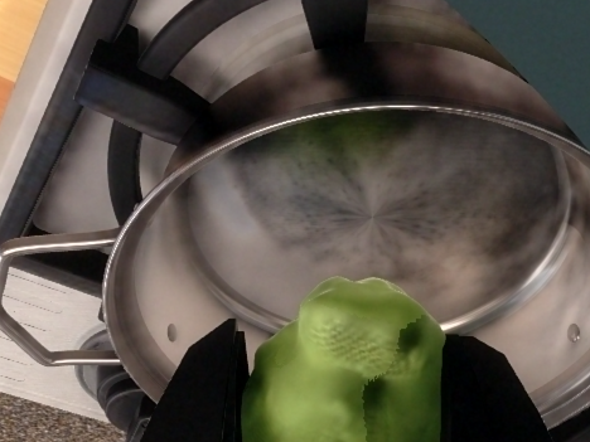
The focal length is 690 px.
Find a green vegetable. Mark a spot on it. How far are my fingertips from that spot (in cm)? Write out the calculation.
Where the fingertips would meet: at (340, 361), depth ≈ 11.8 cm
Green vegetable: at (339, 365), depth ≈ 9.8 cm
Ahead = object depth - fingertip depth = 9.8 - 11.8 = -2.0 cm
Right of the fingertips ≈ -0.1 cm
Down from the fingertips ≈ -0.5 cm
Straight-line distance = √(ahead² + right² + down²) = √((-2.0)² + (-0.1)² + (-0.5)²) = 2.1 cm
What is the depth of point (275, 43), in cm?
13.9
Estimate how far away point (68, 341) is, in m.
0.204
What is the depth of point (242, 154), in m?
0.135
